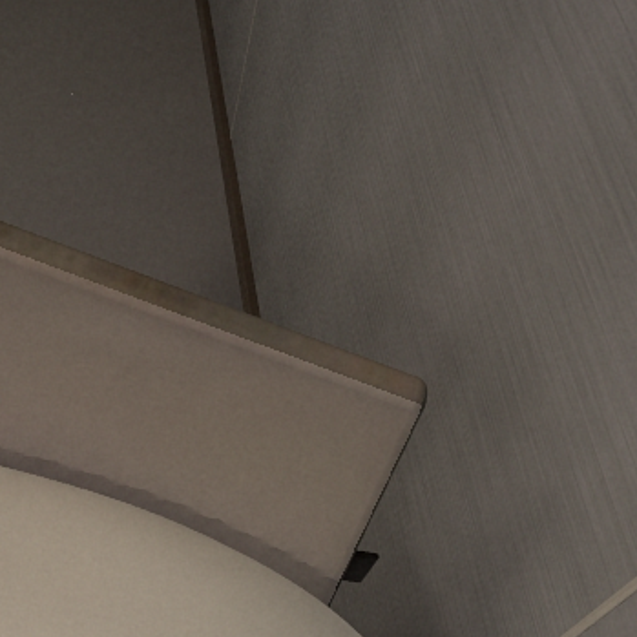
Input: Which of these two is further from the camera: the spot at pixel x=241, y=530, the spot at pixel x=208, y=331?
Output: spot at pixel x=241, y=530
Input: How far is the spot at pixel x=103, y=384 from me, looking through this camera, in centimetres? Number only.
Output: 67.1
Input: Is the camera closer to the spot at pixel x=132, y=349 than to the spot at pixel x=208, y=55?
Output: yes
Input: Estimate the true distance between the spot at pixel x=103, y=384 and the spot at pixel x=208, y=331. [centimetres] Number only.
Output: 10.2
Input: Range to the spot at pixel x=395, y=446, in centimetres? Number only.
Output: 64.8
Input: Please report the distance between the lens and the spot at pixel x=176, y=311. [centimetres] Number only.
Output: 61.7
